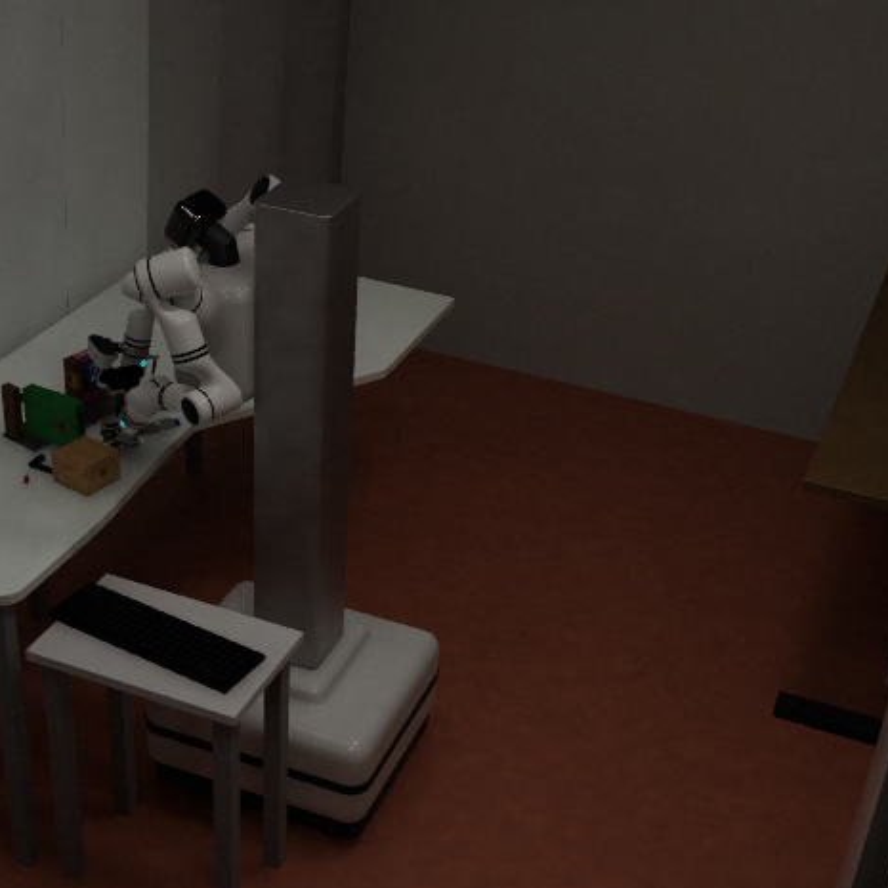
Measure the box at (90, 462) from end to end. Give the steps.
Physical size ≈ 15.1 cm
Edge pixels: (55, 483), (117, 448)
Size in pixels = √((117 - 55)² + (483 - 448)²) = 71 px
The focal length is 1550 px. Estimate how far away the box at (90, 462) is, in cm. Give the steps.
Distance from the camera = focal length · physical size / size in pixels = 1550 · 15.1 / 71 = 329.6 cm
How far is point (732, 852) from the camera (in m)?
3.568
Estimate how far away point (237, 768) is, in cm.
304.1
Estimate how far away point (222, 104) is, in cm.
446.2
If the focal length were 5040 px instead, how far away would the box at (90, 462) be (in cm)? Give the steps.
Distance from the camera = focal length · physical size / size in pixels = 5040 · 15.1 / 71 = 1071.9 cm
